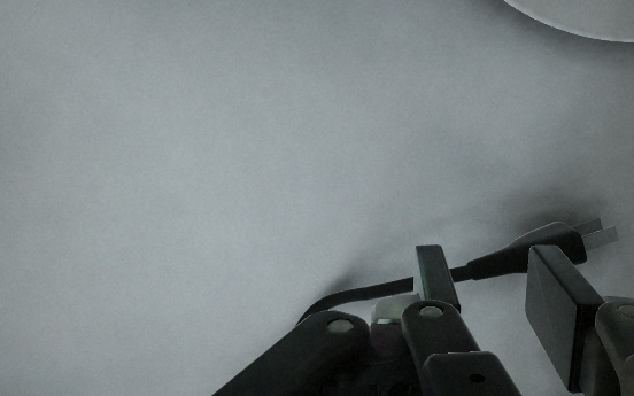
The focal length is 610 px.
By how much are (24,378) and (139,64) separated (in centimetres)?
16.1

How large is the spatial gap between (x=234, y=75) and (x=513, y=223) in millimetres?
128

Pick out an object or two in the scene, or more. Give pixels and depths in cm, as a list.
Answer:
- black power cord [518,251]: 22.8 cm

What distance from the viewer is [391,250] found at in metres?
0.258

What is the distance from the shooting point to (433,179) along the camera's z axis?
247 mm

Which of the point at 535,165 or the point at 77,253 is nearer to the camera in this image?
the point at 535,165

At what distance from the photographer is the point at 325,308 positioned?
263mm

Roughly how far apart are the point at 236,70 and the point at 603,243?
15.9 centimetres

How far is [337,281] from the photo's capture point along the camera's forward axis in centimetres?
26.4

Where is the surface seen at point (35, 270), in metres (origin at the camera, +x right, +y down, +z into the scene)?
(-0.124, 0.032, 0.271)

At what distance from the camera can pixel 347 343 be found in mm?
110

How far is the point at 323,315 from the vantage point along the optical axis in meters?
0.119

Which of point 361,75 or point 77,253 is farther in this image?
point 77,253

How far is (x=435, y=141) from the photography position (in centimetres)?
24.2

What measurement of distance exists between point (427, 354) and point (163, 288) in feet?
0.615

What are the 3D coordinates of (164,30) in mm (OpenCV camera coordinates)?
(-58, -64, 235)

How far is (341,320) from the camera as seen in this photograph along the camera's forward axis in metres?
0.118

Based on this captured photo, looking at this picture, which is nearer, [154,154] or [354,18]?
[354,18]
